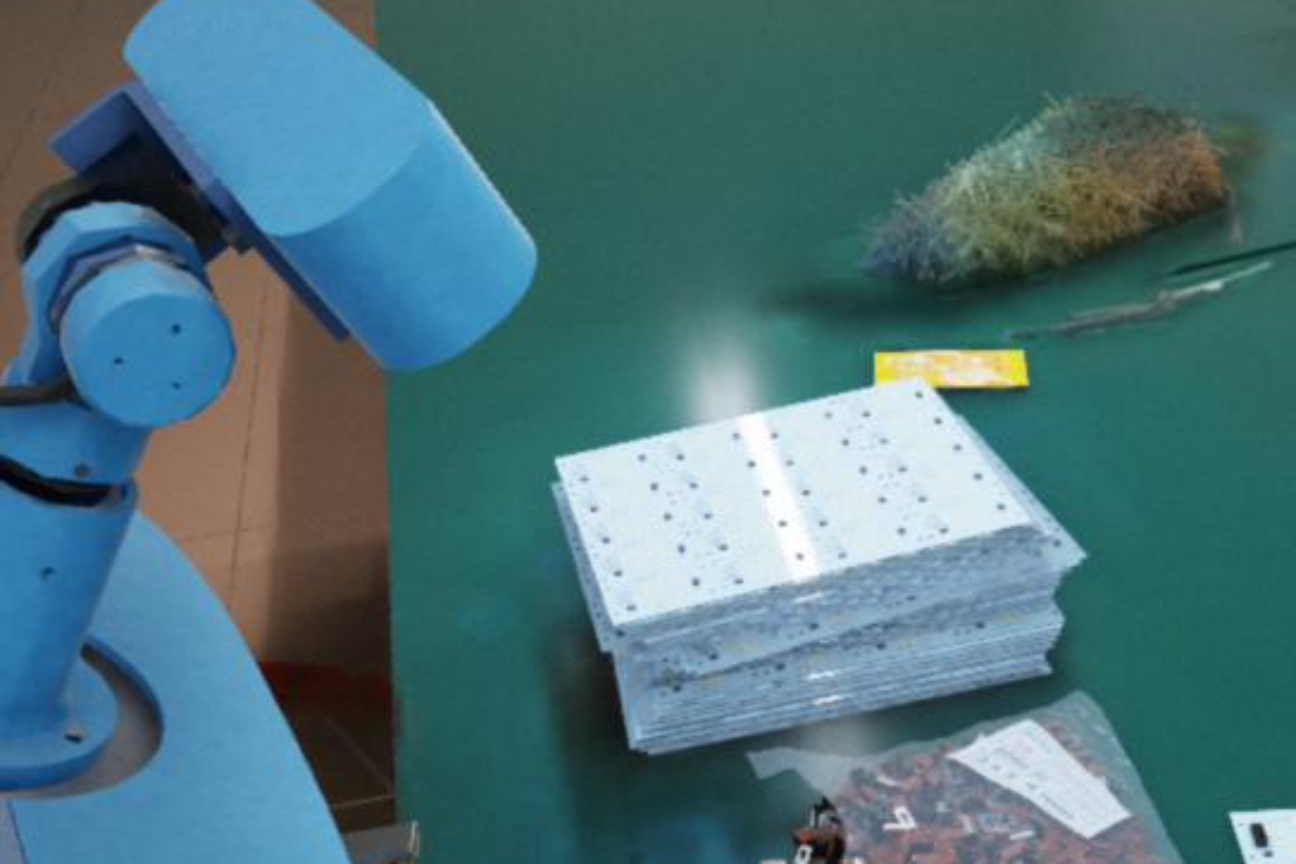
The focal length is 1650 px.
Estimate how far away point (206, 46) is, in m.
0.395
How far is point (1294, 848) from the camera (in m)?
0.839
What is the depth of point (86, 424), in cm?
37.0
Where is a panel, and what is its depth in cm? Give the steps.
Pixel: (670, 491)
Edge pixels: (583, 543), (974, 445)
Span in the image = sqrt((974 - 583)^2 + (543 - 445)^2) = 403 px
Physical span ≈ 23.9 cm
Distance = focal length * physical span / span in the image = 1650 * 23.9 / 403 = 97.9 cm
